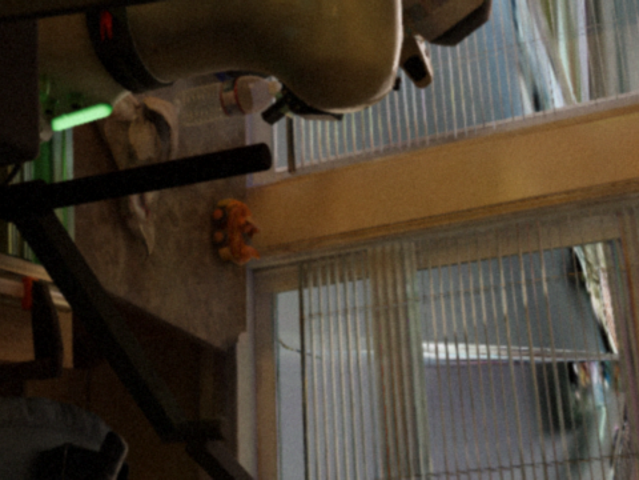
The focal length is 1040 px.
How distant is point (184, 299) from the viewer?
1.745 meters

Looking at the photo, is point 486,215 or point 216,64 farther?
point 486,215

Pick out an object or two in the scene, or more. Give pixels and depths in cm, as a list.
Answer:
- window blind (408,404): 189.9 cm
- orange toy car (236,240): 187.9 cm
- clear water bottle (220,107): 177.6 cm

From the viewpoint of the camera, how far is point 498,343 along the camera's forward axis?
1873mm

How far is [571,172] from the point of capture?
1.904 metres

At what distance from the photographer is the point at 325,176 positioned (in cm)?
209.7

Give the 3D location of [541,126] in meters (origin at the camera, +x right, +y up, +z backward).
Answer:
(0.415, 0.213, -1.977)

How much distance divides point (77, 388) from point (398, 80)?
4.172ft

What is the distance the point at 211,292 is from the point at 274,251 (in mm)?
279

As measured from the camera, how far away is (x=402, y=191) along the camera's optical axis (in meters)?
2.021

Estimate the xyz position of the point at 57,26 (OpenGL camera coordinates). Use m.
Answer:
(-0.241, 0.197, -0.952)

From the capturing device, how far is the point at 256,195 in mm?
2146

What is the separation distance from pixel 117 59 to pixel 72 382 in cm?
134.2

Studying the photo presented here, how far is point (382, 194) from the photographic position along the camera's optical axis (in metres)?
2.036

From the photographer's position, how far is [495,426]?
5.988 feet

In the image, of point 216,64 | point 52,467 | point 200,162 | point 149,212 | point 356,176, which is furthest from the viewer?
point 356,176

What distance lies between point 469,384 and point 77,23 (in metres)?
1.121

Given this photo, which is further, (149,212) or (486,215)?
(486,215)
